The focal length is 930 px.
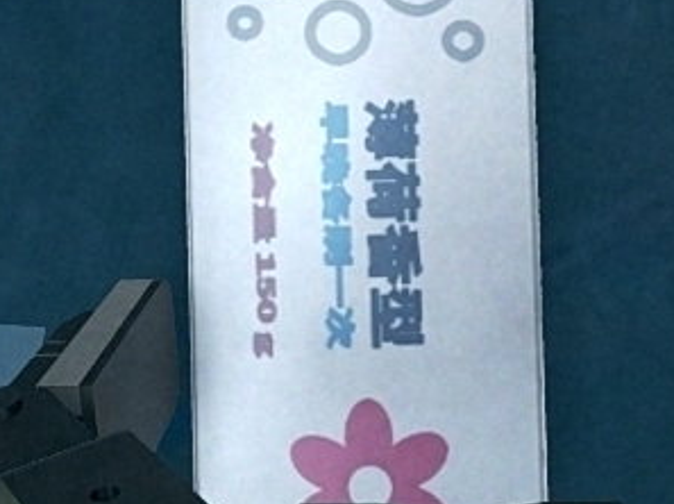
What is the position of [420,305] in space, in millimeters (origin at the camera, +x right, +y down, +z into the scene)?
(14, 8, 149)

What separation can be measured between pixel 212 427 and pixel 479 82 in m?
0.07

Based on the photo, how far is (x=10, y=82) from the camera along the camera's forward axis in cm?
19.4

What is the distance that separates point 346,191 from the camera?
14.9 cm

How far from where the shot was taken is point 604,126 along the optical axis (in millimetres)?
186

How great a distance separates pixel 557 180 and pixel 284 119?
0.214 feet

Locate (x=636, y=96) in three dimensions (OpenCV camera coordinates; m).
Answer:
(0.062, -0.032, 0.186)

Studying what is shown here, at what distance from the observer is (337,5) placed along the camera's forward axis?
5.87 inches

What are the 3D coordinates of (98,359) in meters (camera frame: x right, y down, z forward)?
(-0.030, 0.013, 0.120)

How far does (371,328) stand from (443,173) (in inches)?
1.07

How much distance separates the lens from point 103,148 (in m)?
0.19

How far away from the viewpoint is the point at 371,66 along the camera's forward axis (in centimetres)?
14.9

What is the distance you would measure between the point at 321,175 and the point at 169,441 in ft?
0.24

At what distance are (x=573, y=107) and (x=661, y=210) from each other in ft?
0.09

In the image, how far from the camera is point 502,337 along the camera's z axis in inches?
5.81

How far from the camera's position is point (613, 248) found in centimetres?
18.7

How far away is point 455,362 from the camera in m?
0.15
